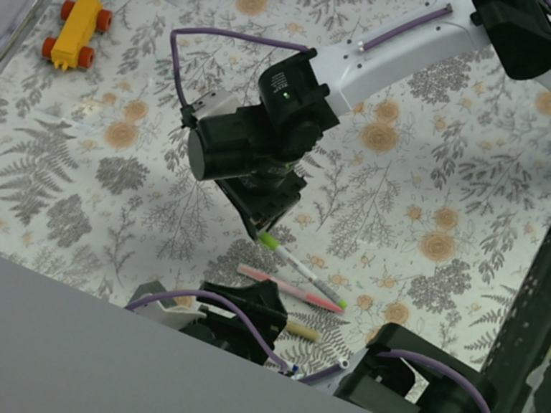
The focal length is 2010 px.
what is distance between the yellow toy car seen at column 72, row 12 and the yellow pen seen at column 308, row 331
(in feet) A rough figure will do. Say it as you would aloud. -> two feet
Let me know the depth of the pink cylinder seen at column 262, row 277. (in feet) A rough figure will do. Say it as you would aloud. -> eight feet
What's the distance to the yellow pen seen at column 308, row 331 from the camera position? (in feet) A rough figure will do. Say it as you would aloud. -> eight feet
